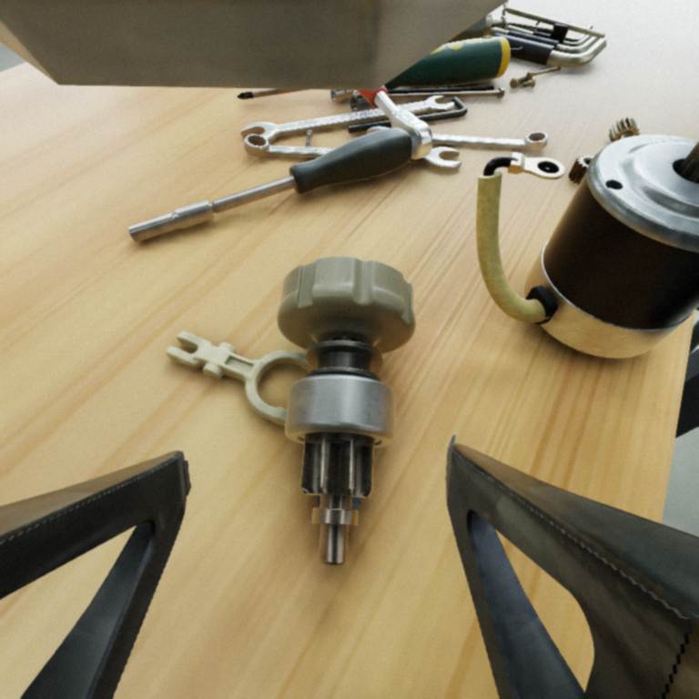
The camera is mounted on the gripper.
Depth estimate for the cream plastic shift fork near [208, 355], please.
7.3 inches

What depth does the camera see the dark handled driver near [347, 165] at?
10.2 inches

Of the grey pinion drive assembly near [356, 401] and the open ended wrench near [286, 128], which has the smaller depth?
the grey pinion drive assembly

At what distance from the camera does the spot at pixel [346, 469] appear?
5.3 inches

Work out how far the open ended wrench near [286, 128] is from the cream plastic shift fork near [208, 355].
8.5 inches

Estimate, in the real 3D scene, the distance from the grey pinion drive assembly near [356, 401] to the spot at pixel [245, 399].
2.8 inches

